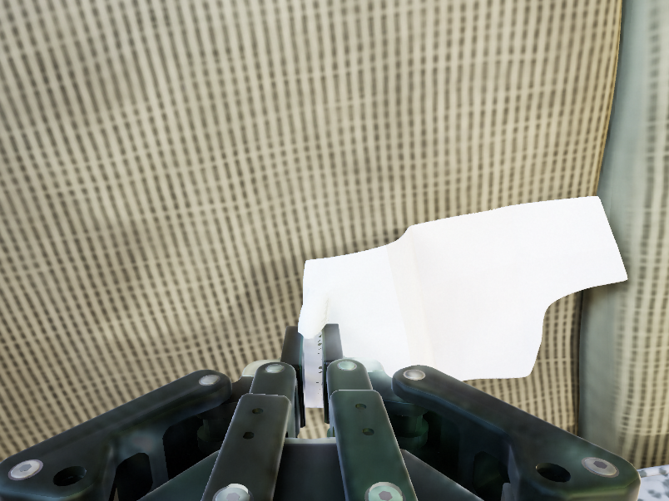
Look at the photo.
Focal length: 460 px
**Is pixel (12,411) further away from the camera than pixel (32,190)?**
yes

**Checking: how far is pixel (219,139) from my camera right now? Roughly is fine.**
20 cm

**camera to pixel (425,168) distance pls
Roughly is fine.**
21 cm

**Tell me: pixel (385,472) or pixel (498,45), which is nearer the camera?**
pixel (385,472)

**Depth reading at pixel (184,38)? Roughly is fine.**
19 cm

